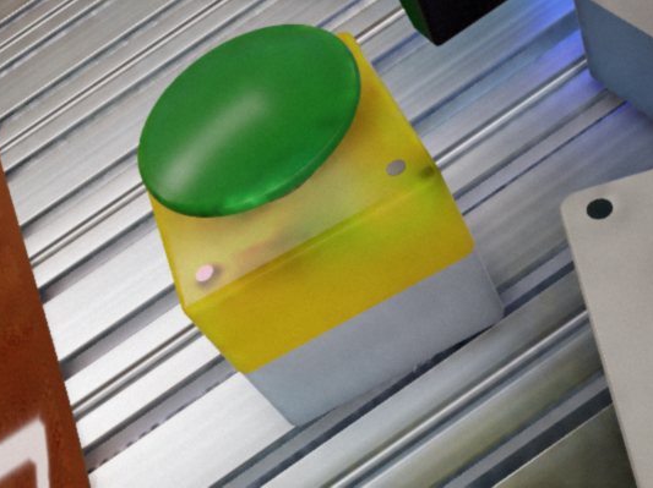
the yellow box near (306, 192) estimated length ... 10.4 cm
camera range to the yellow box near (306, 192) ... 23.2 cm
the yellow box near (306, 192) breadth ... 7.0 cm
